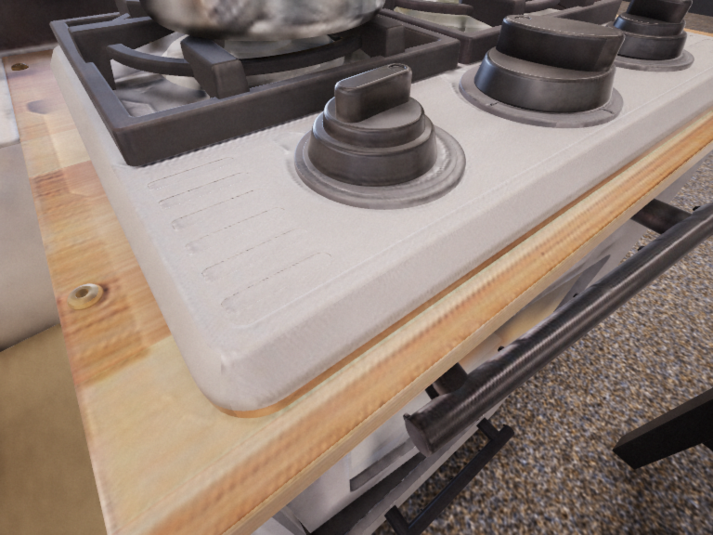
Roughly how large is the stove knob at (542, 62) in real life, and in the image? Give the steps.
Real size ≈ 4.3 cm
Endpoints: (488, 50), (614, 78)
Apparent size = √((614 - 488)² + (78 - 50)²) = 129 px
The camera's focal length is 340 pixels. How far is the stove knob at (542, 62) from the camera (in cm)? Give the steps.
Distance = focal length × real size / apparent size = 340 × 4.3 / 129 = 11.3 cm
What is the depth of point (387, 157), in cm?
8.2
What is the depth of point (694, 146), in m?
0.130
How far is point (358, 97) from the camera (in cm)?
7.9
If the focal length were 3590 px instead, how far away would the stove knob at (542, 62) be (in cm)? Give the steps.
Distance = focal length × real size / apparent size = 3590 × 4.3 / 129 = 119.7 cm
